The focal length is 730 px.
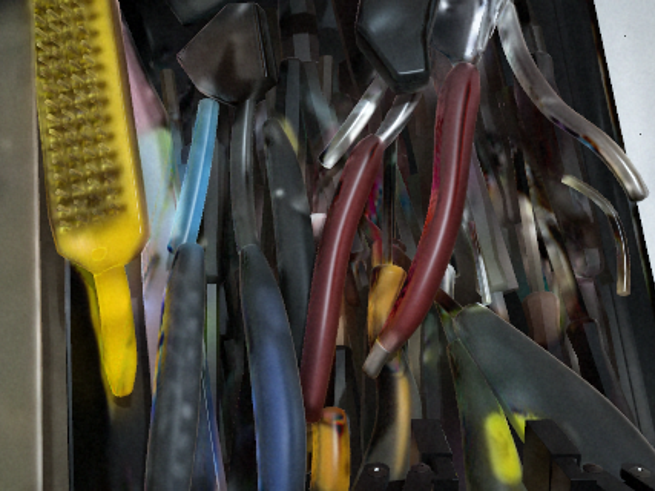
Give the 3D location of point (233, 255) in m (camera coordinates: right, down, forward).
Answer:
(-0.045, 0.005, 0.355)

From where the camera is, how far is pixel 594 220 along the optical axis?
294 mm

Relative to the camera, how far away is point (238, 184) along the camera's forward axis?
1.009 feet

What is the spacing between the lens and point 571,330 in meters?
0.278

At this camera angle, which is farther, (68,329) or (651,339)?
(68,329)

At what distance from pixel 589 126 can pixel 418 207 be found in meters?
0.089

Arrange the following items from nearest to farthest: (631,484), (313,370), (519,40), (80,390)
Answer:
(631,484)
(313,370)
(519,40)
(80,390)

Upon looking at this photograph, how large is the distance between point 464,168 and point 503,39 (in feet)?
0.209

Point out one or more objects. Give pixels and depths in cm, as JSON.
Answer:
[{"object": "red handled pliers", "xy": [462, 89], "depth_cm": 28.3}, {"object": "yellow spotted screwdriver", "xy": [494, 436], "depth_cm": 24.8}, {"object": "curved grey handle", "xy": [520, 60], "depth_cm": 28.8}, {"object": "yellow wire brush", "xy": [86, 171], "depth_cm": 32.8}]

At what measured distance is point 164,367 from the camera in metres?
0.271

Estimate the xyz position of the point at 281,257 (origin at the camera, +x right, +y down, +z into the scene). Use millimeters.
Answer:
(-18, 5, 292)

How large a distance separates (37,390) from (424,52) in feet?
0.675

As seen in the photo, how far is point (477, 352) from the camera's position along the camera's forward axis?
10.34 inches

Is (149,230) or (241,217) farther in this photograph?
(149,230)

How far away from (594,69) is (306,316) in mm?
155

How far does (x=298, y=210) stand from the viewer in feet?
0.975

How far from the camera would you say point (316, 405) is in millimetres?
264

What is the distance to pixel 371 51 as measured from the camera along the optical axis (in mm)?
283
